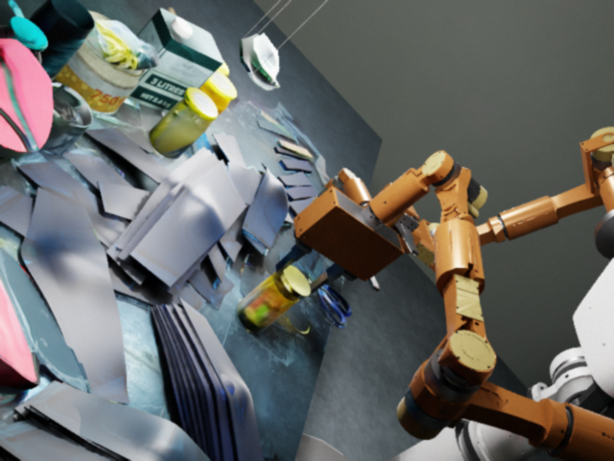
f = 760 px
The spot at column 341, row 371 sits 2.87 m from the camera.
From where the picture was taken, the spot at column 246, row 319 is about 1.22 m away.
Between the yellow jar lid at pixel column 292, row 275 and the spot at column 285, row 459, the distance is 0.28 m.
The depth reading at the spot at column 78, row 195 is 1.10 m.
